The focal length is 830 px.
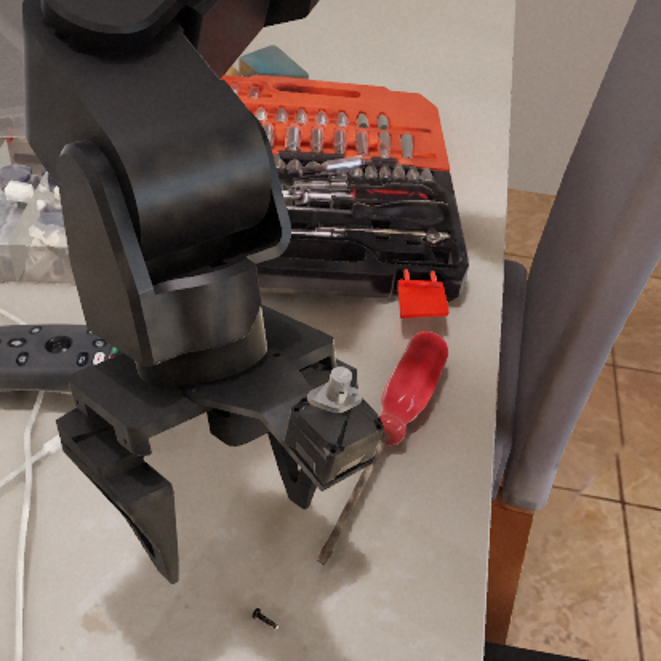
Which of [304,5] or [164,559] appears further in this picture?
[304,5]

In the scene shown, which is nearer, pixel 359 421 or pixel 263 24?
pixel 359 421

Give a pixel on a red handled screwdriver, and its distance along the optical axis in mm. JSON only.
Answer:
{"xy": [413, 386], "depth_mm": 545}

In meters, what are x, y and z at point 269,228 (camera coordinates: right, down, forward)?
(-0.025, -0.042, 0.344)

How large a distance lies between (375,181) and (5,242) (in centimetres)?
32.7

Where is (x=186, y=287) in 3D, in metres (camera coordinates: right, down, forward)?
(-0.054, -0.016, 0.311)

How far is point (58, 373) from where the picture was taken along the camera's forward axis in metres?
0.524

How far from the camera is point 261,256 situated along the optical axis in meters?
0.333

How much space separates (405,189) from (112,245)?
1.608 feet

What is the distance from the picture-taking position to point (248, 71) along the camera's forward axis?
992mm

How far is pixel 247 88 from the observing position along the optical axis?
3.048ft

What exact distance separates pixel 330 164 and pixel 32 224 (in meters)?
0.271

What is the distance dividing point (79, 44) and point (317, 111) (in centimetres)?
60.1

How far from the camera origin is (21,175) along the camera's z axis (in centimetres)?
72.7

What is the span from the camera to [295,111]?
2.926 feet

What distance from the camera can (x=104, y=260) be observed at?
0.309m

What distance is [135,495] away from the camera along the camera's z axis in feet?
1.062

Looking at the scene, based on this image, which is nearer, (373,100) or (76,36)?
(76,36)
